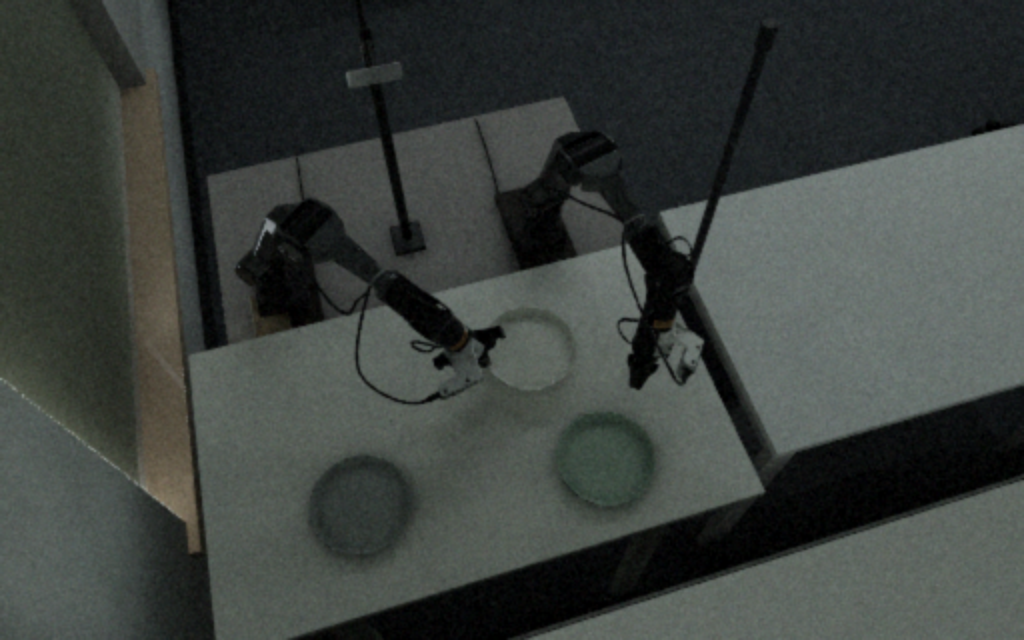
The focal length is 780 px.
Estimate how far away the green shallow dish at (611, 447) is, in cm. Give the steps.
Real span ≈ 18.6 cm
Edges: (556, 459), (655, 459)
Span in the image = 655 − 556 = 99 px
Distance from the camera = focal length × real span ÷ span in the image = 780 × 18.6 ÷ 99 = 146.5 cm
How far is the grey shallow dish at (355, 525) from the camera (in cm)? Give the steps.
Real span ≈ 18.4 cm
Edges: (323, 541), (397, 467)
Span in the image = √((397 − 323)² + (541 − 467)²) = 105 px
Distance from the camera = focal length × real span ÷ span in the image = 780 × 18.4 ÷ 105 = 136.7 cm
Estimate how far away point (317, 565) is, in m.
1.379
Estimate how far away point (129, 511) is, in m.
1.501
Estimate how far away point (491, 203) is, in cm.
184.1
